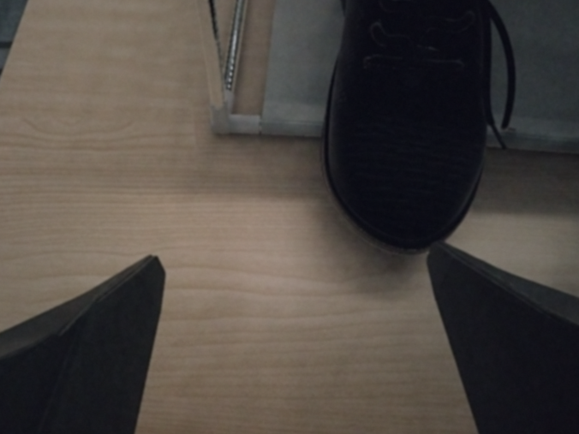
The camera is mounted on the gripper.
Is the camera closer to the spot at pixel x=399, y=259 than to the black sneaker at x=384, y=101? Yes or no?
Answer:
No.
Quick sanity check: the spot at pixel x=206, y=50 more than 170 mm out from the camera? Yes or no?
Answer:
Yes.
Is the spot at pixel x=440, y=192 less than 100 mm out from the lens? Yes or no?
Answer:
No.
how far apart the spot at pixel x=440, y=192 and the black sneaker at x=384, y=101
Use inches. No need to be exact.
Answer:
2 in.
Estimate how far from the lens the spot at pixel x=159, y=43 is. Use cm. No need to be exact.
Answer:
36 cm.
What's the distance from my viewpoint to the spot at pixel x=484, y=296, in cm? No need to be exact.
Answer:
11 cm.
